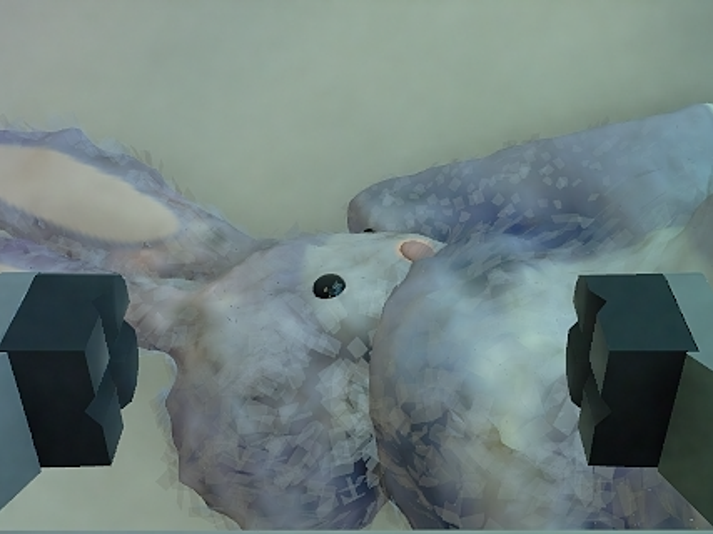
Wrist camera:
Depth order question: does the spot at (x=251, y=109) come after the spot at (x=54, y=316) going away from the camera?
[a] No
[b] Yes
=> b
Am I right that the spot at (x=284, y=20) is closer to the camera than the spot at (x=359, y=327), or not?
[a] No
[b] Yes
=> a
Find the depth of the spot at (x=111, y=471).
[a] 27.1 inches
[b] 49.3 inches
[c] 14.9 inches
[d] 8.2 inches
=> c
